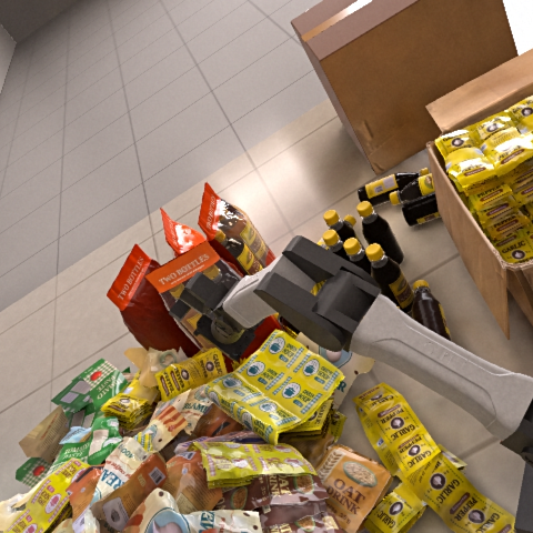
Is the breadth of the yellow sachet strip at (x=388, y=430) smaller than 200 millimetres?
yes
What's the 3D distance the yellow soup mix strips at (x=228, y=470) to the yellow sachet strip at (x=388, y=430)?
308 millimetres
